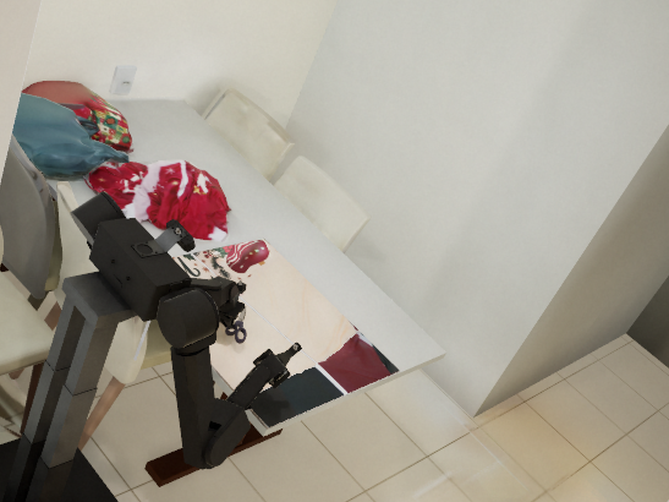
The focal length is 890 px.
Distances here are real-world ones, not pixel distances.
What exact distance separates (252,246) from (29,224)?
80.0 centimetres

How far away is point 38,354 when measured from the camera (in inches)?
115.94

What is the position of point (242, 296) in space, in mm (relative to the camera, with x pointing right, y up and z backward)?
(-319, -159, -3089)

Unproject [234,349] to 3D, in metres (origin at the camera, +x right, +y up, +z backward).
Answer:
(-0.321, -0.315, -2.846)

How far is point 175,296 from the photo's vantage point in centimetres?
217.7

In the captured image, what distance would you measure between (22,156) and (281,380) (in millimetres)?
1204

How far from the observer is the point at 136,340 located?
117.41 inches

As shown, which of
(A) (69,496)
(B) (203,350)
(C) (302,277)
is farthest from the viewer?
(C) (302,277)

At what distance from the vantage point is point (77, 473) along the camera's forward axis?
2900 millimetres

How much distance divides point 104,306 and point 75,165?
47.56 inches

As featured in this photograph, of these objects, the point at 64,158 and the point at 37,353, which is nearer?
the point at 37,353

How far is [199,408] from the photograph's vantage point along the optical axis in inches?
87.09

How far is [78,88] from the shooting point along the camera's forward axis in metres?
3.668

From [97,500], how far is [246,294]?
32.69 inches

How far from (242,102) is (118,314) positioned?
6.675ft

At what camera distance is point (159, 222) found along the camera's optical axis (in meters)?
3.235

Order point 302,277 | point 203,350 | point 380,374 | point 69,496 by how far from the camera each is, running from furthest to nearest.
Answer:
point 302,277 > point 380,374 > point 69,496 > point 203,350

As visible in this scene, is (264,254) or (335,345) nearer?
(335,345)

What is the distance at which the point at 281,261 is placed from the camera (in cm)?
336.4

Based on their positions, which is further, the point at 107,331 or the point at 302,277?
the point at 302,277

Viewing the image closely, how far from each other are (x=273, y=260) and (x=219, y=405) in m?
1.066

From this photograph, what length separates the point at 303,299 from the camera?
126.78 inches

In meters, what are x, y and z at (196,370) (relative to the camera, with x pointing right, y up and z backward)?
(-0.339, -0.292, -2.179)
